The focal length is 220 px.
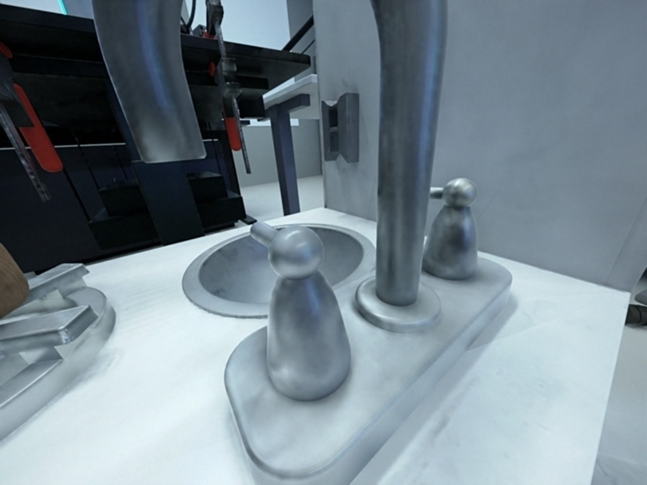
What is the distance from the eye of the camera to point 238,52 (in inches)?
14.63

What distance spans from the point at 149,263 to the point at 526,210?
0.310 meters

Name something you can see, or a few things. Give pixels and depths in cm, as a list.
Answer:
- tap knob (316, 356): 6.5 cm
- tap spout (413, 151): 7.2 cm
- panel (322, 152): 31.8 cm

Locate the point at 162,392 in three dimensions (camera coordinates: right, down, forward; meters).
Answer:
(-0.067, 0.062, 0.092)

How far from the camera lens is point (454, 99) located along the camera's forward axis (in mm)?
169

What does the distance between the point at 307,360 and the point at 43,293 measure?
0.577ft

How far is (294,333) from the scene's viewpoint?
63 mm

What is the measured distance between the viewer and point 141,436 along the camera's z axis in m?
0.078

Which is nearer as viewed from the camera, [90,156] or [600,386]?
[600,386]

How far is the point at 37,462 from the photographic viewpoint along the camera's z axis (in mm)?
73

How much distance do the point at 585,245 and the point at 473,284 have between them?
0.279 ft

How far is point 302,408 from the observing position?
6.8 cm

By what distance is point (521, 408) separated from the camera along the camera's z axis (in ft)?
0.255

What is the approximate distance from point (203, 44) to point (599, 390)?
53.0 centimetres

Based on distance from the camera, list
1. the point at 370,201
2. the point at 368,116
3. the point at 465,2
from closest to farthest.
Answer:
the point at 465,2
the point at 368,116
the point at 370,201

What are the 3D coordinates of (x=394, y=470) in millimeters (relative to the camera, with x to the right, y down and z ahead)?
(21, 67, 66)

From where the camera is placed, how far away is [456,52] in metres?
0.160

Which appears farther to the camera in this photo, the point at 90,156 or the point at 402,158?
the point at 90,156
